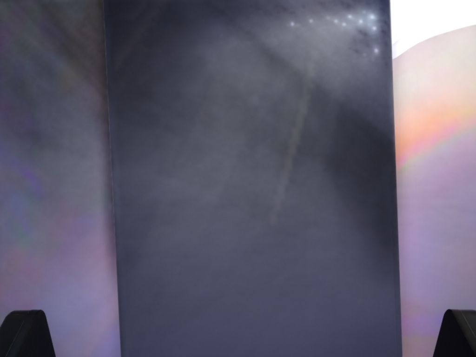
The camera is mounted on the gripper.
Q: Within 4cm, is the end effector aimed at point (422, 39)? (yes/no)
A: No
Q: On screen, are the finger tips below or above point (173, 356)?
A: Above
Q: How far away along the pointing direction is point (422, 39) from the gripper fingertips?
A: 7cm
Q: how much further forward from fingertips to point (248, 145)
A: 3cm
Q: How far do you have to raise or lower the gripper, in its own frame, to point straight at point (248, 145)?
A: 3cm up
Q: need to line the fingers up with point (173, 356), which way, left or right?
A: Left
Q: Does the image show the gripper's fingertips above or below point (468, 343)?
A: Above
